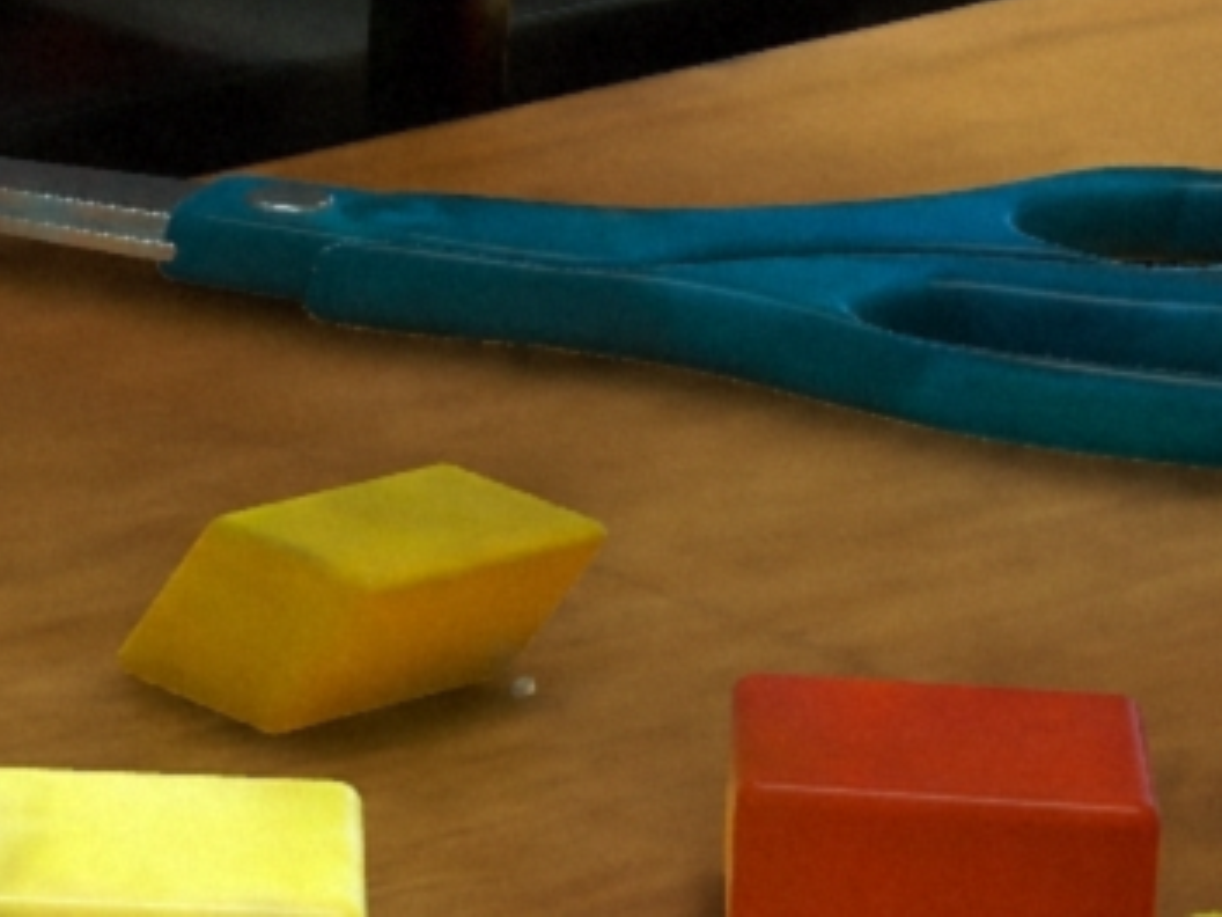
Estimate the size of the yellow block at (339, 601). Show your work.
Physical size ≈ 4.3 cm
Edges: (118, 657), (603, 536)
Apparent size = √((603 - 118)² + (657 - 536)²) = 500 px
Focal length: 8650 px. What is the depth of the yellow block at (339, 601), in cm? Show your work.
Depth = focal length · physical size / apparent size = 8650 · 4.3 / 500 = 74.4 cm
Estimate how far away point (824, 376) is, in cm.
82.6
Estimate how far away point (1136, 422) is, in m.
0.81
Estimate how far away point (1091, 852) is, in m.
0.68
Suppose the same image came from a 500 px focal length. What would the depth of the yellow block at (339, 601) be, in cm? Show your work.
Depth = focal length · physical size / apparent size = 500 · 4.3 / 500 = 4.3 cm
